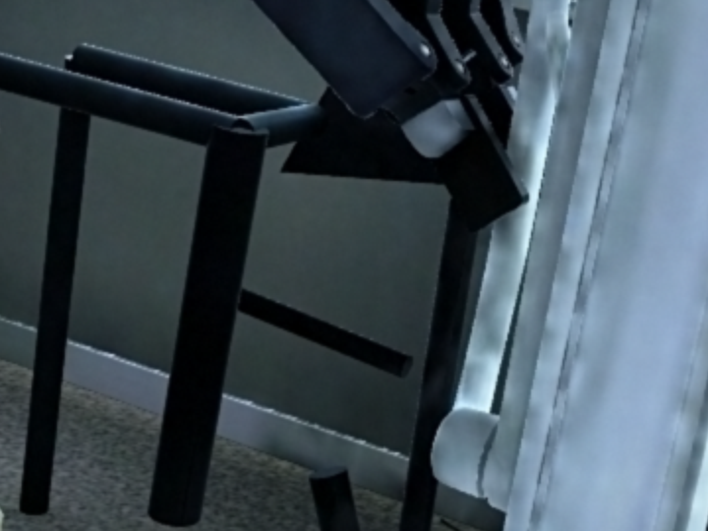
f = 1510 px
Query: Who is nearer to the camera, point (431, 24) or point (657, 181)?
Result: point (657, 181)
Query: Who is nearer to the camera, point (61, 362) or point (471, 408)?
Result: point (471, 408)
Query: Who is nearer to the camera, point (303, 44) or point (683, 276)?
Result: point (683, 276)
Query: Please report the distance between the lens and point (636, 97). Give it in centimeters. Just the number.
Result: 35.3
Query: Can you measure point (61, 362) to point (636, 97)? Give it in centimeters. Just the number.
Result: 199.9
